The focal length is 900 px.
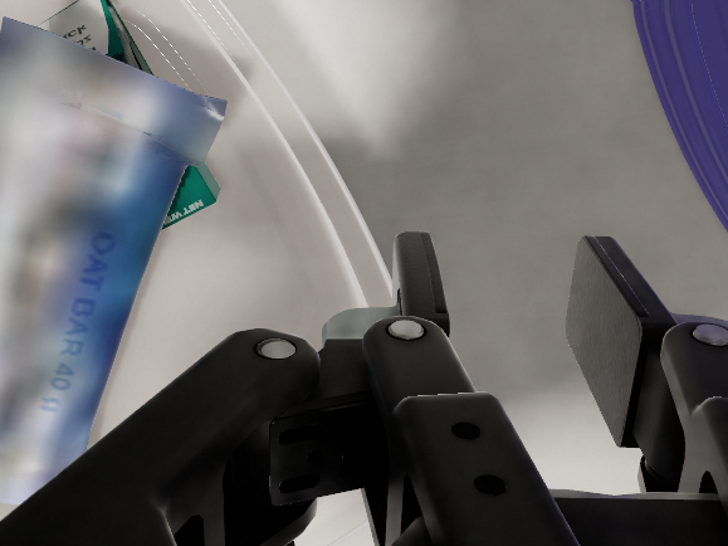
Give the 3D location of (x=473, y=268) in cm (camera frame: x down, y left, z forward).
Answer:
(-0.1, -2.9, 24.3)

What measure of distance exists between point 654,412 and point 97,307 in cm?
13.6

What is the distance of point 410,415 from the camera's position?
0.10 m

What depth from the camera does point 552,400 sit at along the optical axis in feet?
0.86

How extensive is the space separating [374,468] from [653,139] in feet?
0.46

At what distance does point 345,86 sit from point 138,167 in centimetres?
5.8

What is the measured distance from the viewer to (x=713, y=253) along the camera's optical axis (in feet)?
0.80

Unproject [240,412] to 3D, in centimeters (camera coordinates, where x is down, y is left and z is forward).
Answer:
(1.7, 1.5, 10.7)

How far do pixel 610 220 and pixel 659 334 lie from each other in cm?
10.9

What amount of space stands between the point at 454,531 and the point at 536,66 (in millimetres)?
160

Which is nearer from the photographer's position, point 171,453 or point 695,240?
point 171,453

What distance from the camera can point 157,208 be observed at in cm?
20.1

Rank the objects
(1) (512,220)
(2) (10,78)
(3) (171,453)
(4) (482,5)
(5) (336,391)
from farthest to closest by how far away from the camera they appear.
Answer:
(1) (512,220), (4) (482,5), (2) (10,78), (5) (336,391), (3) (171,453)

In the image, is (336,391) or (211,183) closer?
(336,391)

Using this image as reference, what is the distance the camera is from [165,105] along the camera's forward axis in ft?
0.59

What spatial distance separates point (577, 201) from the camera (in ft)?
0.77

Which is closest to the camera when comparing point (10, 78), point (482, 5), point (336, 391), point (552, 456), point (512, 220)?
point (336, 391)

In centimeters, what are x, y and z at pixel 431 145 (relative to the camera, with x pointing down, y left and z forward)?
(-3.3, -1.7, 22.9)

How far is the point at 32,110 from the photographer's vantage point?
0.600 ft

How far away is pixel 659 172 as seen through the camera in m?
0.23

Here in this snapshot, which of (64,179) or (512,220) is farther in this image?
(512,220)

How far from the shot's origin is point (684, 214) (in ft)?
0.78

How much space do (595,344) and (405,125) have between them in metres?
0.09
